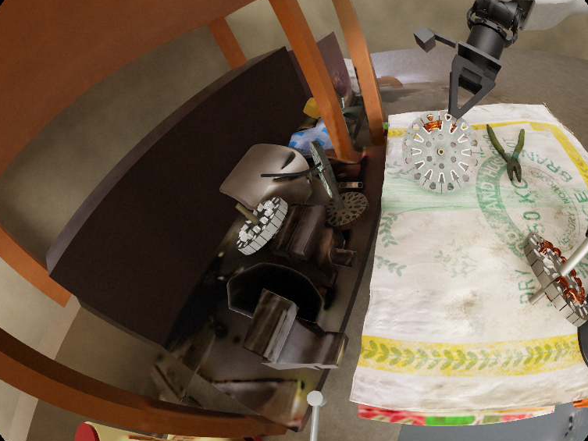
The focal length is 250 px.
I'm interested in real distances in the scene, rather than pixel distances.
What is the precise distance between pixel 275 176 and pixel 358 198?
0.583 ft

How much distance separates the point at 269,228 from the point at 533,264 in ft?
1.202

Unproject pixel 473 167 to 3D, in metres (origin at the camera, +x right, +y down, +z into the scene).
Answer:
(0.263, -0.078, 0.297)

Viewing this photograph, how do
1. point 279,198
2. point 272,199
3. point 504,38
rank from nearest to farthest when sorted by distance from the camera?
point 504,38 → point 279,198 → point 272,199

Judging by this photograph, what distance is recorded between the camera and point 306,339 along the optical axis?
0.277 metres

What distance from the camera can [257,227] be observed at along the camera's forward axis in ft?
1.375

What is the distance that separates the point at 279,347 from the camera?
10.10 inches

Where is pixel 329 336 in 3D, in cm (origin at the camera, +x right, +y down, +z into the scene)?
(4.3, 14.2, 28.1)

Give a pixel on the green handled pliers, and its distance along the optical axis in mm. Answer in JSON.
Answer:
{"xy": [492, 136], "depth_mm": 357}

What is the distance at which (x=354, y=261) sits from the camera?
0.401 m

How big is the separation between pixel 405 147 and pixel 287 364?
345 mm

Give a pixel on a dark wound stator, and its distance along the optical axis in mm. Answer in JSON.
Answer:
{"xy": [539, 259], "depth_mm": 153}

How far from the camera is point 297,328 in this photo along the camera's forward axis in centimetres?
28.3

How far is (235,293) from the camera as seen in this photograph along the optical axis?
0.384m

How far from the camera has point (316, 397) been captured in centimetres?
28.9

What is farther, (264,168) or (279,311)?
(264,168)

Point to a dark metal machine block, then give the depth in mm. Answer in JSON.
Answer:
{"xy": [283, 345], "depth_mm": 262}

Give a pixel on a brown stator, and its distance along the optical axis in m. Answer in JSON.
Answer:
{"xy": [337, 213], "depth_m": 0.502}

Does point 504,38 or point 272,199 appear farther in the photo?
point 272,199

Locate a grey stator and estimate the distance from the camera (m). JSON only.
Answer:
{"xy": [436, 151], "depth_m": 0.324}

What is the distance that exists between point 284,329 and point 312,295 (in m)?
0.084

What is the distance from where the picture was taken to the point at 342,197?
0.540 meters
